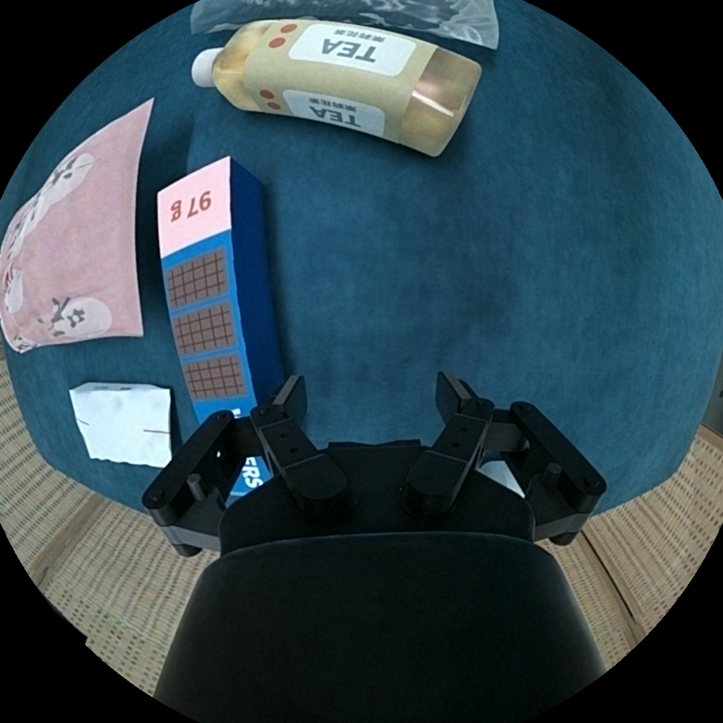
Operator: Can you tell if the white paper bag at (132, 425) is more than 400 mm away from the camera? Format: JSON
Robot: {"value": false}
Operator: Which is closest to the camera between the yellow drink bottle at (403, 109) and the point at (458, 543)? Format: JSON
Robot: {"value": "point at (458, 543)"}
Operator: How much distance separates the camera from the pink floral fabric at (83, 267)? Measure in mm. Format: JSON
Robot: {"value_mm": 102}
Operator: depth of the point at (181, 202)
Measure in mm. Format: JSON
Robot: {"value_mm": 111}
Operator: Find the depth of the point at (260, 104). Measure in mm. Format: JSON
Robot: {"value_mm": 110}
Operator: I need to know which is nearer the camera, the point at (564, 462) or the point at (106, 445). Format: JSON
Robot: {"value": "point at (564, 462)"}
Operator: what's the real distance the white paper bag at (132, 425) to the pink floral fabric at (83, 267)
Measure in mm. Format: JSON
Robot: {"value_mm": 160}
